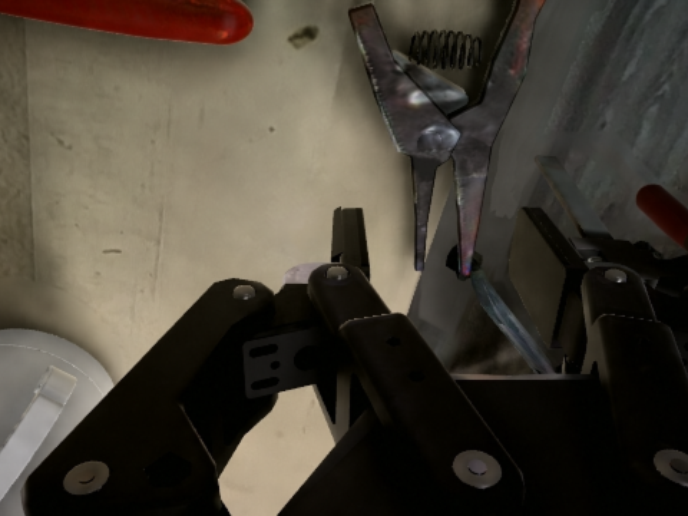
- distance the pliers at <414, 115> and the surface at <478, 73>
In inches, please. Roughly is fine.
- Measured point to point, the pliers at <414, 115> and the surface at <478, 73> are 1 in apart.
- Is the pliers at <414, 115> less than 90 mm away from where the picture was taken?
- no
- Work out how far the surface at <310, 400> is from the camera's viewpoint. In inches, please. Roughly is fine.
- Measured from the camera, the surface at <310, 400> is 10 in away.
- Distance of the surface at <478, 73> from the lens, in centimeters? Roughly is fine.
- The depth of the surface at <478, 73> is 19 cm.
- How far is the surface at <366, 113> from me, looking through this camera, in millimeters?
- The distance from the camera to the surface at <366, 113> is 193 mm.
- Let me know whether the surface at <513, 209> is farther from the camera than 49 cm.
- yes
